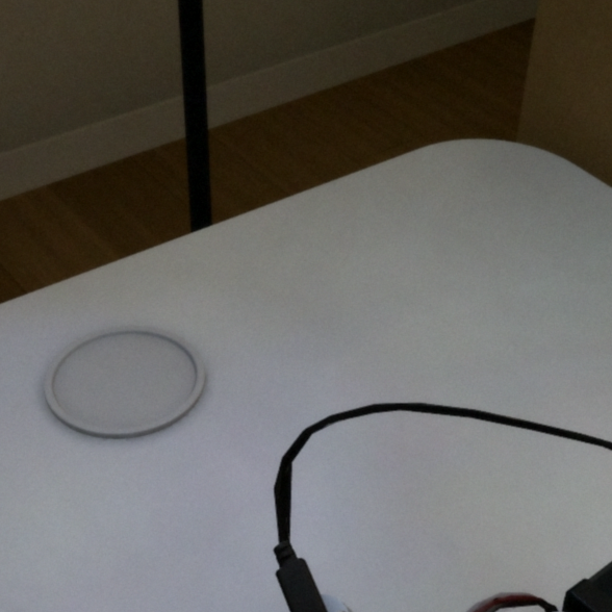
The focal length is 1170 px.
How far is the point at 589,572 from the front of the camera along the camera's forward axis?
0.63m

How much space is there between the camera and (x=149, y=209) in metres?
2.19

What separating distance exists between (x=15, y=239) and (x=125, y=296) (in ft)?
4.49

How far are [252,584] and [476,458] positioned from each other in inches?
6.24

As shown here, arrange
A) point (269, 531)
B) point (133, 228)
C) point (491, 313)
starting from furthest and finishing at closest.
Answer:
1. point (133, 228)
2. point (491, 313)
3. point (269, 531)

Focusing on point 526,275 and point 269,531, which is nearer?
point 269,531

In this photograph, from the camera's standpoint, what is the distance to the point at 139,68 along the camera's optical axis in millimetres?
2256

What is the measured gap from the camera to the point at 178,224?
2158mm

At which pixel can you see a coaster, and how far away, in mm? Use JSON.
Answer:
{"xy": [91, 370], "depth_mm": 746}

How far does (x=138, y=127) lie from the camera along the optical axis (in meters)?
2.31

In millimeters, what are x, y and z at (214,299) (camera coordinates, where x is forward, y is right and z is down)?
(808, -63, -5)

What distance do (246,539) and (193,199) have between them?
1.699 feet

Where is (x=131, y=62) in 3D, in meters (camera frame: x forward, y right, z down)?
(2.238, -0.333, -0.464)

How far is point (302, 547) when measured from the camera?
641mm

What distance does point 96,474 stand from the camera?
68.1 centimetres

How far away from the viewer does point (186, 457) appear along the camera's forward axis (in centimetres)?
69.2

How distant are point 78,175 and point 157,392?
5.309 feet

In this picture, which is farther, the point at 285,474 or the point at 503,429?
the point at 503,429
